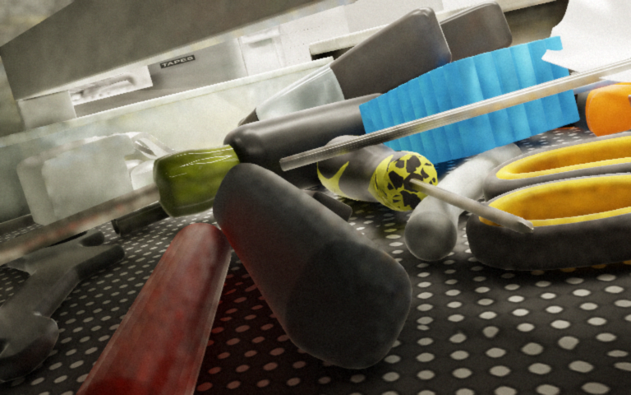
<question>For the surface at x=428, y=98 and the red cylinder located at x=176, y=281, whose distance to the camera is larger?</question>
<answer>The surface at x=428, y=98.</answer>
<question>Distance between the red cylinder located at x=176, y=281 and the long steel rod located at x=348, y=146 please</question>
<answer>98 millimetres.</answer>
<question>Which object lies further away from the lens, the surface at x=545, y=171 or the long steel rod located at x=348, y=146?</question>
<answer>The long steel rod located at x=348, y=146.</answer>
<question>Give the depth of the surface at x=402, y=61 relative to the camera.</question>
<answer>303 millimetres.</answer>
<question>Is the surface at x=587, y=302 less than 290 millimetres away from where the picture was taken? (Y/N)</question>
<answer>Y.</answer>
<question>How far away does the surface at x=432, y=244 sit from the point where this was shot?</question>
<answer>158 millimetres.</answer>
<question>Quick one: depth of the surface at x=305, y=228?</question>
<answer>129 millimetres.</answer>
